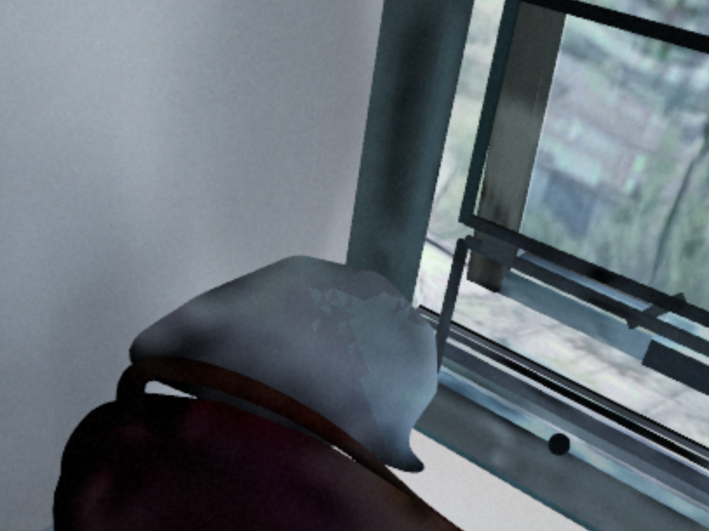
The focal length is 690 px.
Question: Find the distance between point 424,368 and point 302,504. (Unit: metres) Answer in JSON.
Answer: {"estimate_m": 0.096}

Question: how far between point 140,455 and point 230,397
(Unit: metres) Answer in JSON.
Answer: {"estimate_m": 0.049}

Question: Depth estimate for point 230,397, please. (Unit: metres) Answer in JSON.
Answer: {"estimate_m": 0.351}

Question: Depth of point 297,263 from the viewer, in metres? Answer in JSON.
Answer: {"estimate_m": 0.361}

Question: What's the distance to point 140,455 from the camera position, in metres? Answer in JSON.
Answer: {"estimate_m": 0.327}

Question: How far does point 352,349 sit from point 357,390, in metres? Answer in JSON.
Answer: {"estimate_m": 0.022}

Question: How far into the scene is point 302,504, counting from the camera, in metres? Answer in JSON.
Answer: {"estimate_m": 0.318}

